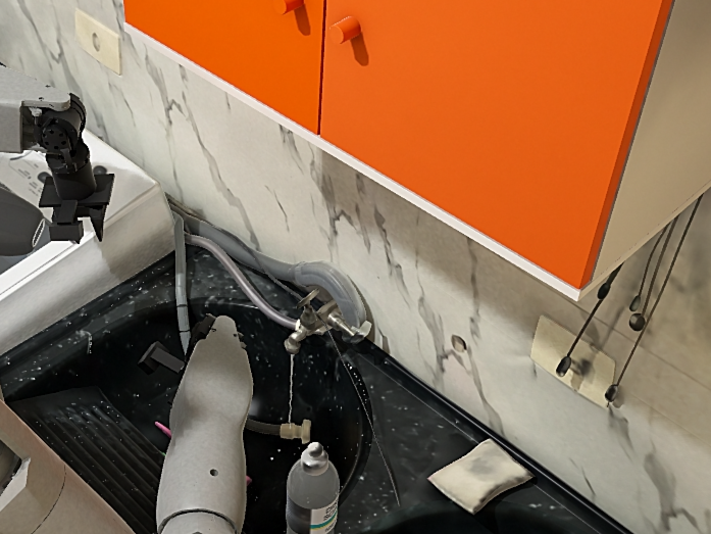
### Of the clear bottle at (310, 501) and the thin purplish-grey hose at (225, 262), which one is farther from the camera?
the thin purplish-grey hose

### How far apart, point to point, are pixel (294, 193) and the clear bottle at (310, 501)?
approximately 0.55 m

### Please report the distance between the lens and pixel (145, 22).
approximately 1.16 m

